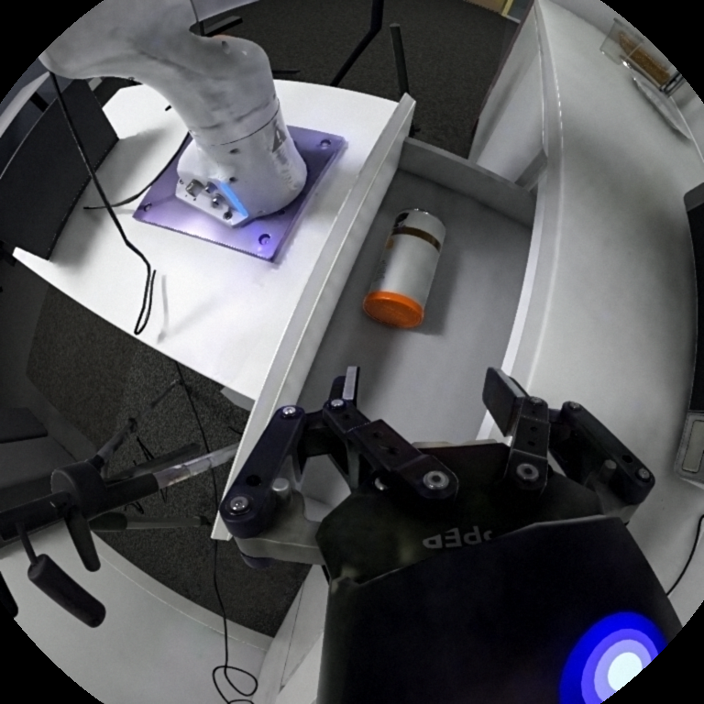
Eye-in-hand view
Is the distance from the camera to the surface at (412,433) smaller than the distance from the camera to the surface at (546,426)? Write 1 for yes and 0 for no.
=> 0
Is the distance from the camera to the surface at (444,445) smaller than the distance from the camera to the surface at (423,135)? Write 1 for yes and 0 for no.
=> 1
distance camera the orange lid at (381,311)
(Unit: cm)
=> 36.5
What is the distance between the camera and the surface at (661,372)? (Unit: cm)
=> 20.5
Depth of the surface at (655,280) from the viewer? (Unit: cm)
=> 21.4
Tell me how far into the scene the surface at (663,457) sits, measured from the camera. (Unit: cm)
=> 19.7
